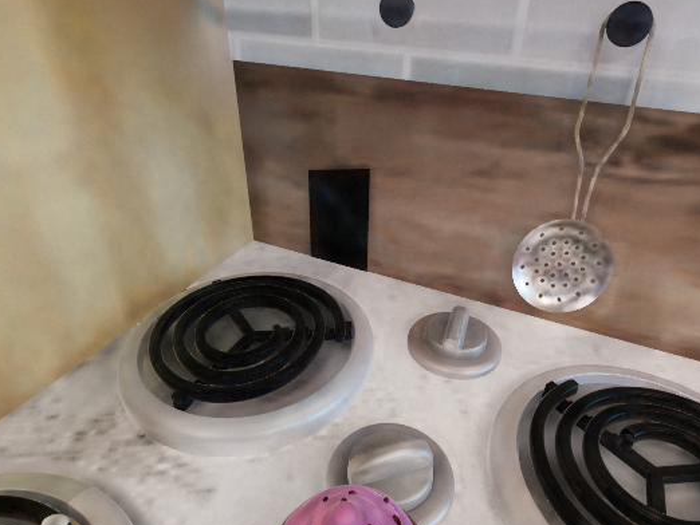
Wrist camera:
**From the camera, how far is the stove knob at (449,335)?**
10.0 inches

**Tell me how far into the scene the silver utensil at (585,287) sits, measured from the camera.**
10.2 inches

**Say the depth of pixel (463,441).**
8.5 inches

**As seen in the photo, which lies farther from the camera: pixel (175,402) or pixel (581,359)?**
Pixel (581,359)

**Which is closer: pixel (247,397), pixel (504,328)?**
Pixel (247,397)

